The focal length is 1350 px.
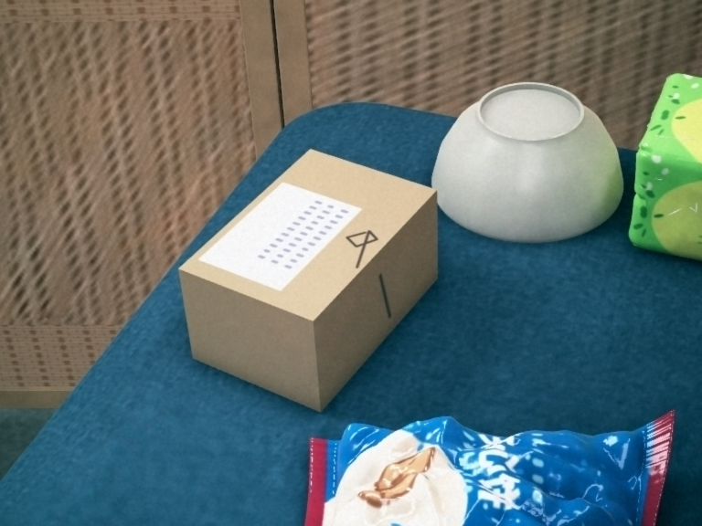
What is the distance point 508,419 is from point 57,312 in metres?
0.992

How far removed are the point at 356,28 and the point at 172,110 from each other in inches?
8.43

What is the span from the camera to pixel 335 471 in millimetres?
645

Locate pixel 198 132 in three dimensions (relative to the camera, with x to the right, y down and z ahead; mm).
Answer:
(-159, -136, 1405)

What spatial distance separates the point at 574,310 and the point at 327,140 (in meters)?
0.224

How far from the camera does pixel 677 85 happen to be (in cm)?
77.9

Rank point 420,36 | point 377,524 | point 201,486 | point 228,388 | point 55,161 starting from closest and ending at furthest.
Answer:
point 377,524, point 201,486, point 228,388, point 420,36, point 55,161

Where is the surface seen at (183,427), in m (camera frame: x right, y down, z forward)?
(-0.085, 0.083, 0.683)

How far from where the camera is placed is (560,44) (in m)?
1.324

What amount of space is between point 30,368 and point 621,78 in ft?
2.567

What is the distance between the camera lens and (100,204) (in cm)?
147.0

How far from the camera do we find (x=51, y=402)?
1.662 metres

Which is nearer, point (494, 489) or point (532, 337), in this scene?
point (494, 489)

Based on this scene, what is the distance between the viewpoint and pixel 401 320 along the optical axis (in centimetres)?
73.8

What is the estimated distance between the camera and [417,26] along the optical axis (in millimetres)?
1316

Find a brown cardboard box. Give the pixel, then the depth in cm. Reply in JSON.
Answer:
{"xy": [354, 278], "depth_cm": 66.9}

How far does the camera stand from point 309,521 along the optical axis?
0.622m
